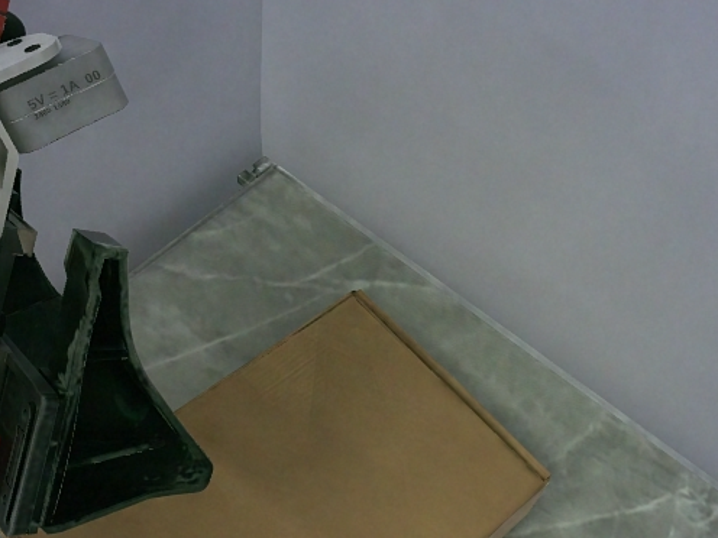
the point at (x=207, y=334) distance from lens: 607 millimeters
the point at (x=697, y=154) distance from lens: 429 millimeters
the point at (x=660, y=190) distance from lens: 461 millimeters
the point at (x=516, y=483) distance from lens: 484 millimeters
